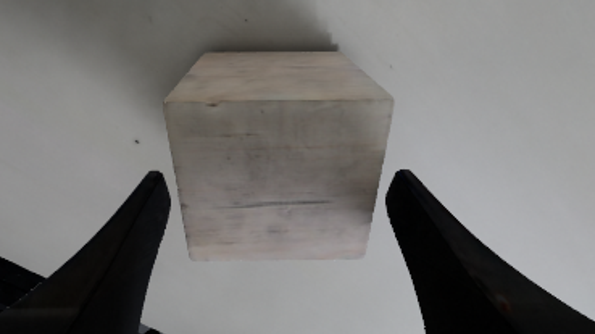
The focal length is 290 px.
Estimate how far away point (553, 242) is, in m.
0.239
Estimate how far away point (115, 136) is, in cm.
19.4
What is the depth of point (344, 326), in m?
0.288
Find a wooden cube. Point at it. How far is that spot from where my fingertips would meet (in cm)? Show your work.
Where the fingertips would meet: at (279, 186), depth ~ 13.0 cm
Wooden cube: at (315, 125), depth ~ 10.2 cm
Forward = object depth - fingertip depth = 10.2 - 13.0 = -2.8 cm
Right of the fingertips ~ 1.1 cm
Down from the fingertips ~ -2.7 cm
Total distance = sqrt(forward**2 + right**2 + down**2) = sqrt((-2.8)**2 + 1.1**2 + (-2.7)**2) = 4.0 cm
